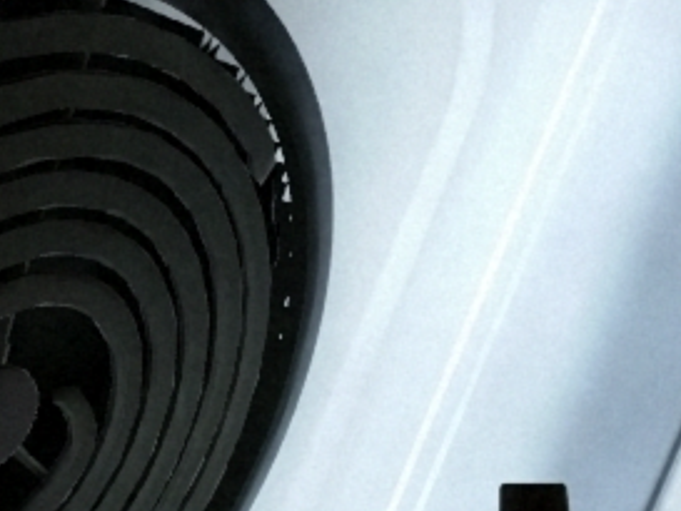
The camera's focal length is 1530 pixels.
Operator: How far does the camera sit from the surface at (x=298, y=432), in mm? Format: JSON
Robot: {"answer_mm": 487}
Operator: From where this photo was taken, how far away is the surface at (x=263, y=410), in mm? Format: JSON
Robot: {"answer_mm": 464}
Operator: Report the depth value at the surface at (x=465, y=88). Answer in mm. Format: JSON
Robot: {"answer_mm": 484}
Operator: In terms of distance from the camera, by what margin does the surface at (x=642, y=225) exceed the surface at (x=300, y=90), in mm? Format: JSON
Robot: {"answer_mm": 83}
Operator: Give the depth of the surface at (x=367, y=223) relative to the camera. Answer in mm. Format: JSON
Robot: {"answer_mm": 473}
